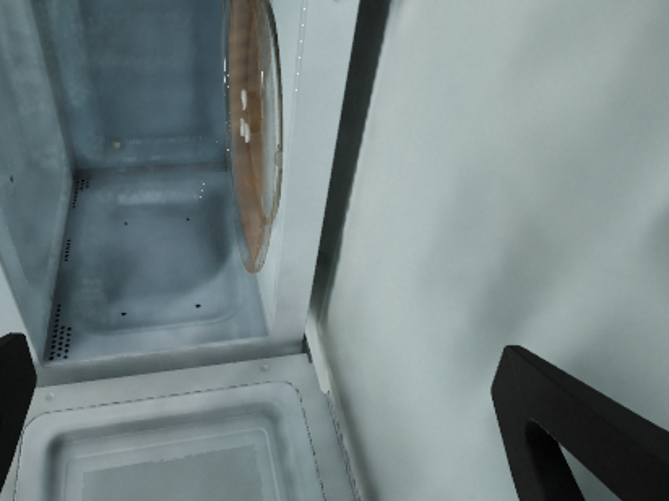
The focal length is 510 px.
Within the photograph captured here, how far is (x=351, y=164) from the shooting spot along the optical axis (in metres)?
0.35

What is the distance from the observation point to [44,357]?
1.228ft

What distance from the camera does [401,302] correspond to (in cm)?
29.4

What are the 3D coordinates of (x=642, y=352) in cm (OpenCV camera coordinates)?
(8.2, 2.7, 15.1)

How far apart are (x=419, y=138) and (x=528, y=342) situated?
110 millimetres

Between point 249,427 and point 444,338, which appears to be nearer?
point 444,338

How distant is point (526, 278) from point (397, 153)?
4.49 inches

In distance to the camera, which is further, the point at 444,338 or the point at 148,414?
the point at 148,414

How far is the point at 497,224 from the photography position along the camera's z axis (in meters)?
0.20

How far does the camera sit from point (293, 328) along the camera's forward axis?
0.42m

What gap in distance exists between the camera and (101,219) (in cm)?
51.8

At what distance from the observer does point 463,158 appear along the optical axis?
222 mm

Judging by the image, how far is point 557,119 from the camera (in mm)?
170

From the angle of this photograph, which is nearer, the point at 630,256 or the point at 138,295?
the point at 630,256

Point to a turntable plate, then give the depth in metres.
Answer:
(257, 85), 0.341 metres

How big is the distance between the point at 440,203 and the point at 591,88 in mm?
94

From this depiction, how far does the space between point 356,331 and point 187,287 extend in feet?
0.63

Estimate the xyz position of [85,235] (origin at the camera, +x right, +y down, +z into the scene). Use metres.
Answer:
(-0.246, -0.014, 0.480)
